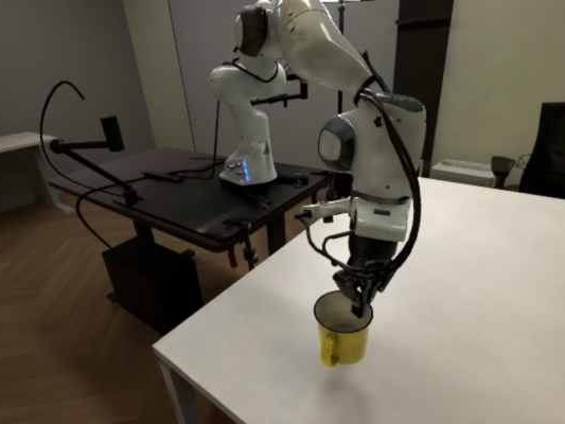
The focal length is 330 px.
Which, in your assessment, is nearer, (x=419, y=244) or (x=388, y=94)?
(x=388, y=94)

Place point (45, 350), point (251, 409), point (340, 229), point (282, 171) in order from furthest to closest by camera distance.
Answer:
1. point (45, 350)
2. point (282, 171)
3. point (340, 229)
4. point (251, 409)

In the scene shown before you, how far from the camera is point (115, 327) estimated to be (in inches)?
68.36

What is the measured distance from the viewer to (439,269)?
2.752 ft

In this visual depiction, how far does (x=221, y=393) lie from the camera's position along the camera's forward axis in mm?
564

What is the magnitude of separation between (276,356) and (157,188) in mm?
927

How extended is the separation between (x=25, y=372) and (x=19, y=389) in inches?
3.70

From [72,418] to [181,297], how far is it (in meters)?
0.61

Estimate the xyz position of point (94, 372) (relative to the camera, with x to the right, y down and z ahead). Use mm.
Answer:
(-860, 735, 1481)

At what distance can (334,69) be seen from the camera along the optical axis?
0.61 meters

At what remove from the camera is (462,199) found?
1190mm

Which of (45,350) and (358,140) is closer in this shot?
(358,140)

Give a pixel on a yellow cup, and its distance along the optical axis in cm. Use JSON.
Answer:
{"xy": [341, 323], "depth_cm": 61.5}

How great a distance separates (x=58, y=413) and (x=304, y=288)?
1259 millimetres

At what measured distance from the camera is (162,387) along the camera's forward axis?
1.40m

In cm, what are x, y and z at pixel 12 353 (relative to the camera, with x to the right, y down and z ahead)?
(-135.4, 70.8, 160.9)

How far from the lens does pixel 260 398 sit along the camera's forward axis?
55.4 cm

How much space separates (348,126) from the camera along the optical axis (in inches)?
19.11
